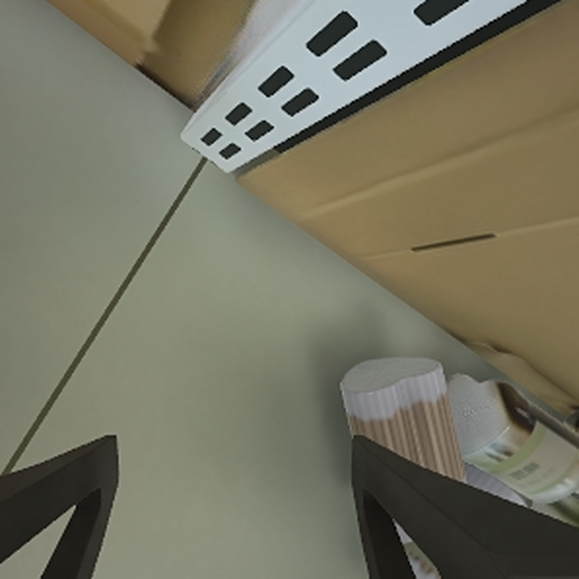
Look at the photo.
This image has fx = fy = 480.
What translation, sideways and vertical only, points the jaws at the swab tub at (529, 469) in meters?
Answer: 0.154 to the right, then 0.086 down
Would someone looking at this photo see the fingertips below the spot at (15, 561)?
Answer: no
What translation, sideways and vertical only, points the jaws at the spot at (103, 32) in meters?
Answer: 0.062 to the left, then 0.136 up
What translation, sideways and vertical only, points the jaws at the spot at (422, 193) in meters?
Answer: 0.070 to the right, then 0.068 up
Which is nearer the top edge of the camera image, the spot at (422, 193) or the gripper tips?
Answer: the spot at (422, 193)
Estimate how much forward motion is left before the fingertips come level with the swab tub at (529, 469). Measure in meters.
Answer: 0.115
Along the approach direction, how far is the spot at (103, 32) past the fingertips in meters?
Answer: 0.107
